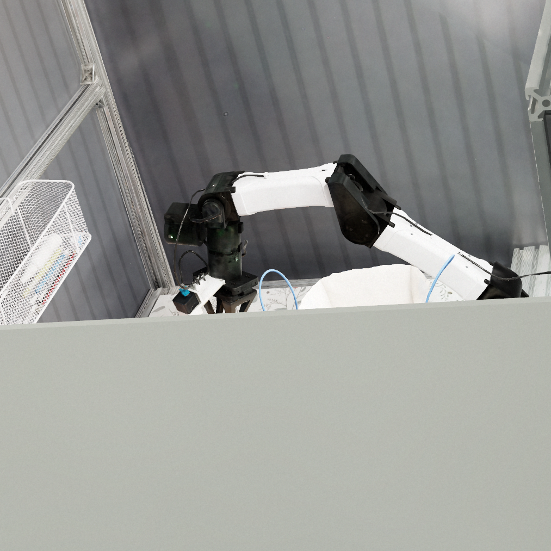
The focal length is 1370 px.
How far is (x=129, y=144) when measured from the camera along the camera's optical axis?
2.676 metres

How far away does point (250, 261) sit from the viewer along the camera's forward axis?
277.2 centimetres

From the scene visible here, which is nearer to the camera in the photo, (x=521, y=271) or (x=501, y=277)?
(x=501, y=277)

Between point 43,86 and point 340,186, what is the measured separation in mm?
593

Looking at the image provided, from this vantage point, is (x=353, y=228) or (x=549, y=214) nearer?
(x=549, y=214)

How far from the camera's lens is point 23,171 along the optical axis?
229.5 centimetres

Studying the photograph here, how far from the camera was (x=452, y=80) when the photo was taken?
241.9 centimetres

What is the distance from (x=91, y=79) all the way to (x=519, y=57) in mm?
788

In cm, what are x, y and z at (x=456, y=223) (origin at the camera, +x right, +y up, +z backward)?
(34.2, 9.8, -259.5)

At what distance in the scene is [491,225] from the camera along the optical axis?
2.580 meters

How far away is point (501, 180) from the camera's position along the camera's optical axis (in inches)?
99.01

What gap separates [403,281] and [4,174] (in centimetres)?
69.2

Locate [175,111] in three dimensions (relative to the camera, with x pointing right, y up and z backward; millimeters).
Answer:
(-190, 312, -2603)

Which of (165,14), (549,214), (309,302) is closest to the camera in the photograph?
(549,214)

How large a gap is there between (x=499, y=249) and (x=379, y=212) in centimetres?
47.4

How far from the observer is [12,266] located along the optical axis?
2300 millimetres

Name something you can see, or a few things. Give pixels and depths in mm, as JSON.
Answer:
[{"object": "white mesh basket", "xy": [27, 257], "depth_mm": 2073}]

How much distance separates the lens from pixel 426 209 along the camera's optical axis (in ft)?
8.495
